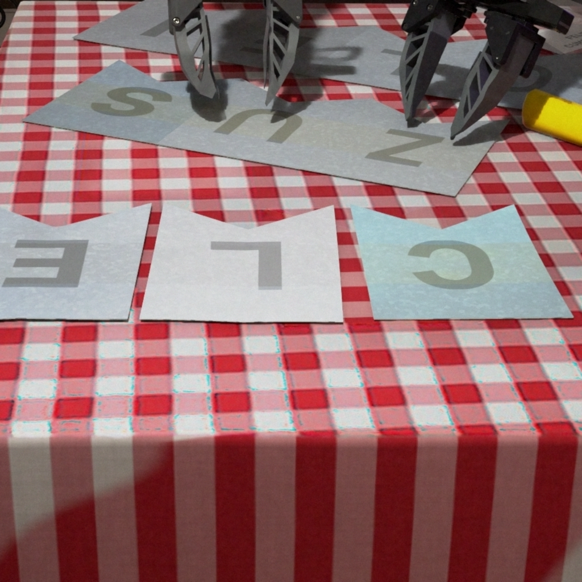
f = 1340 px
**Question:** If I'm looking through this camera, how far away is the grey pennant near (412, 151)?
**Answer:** About 98.8 centimetres

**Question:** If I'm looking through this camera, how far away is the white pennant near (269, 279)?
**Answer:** About 80.3 centimetres

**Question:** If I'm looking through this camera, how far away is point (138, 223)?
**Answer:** About 86.8 centimetres

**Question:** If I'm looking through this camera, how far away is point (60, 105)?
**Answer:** About 105.8 centimetres

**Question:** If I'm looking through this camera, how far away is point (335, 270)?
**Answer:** About 81.6 centimetres

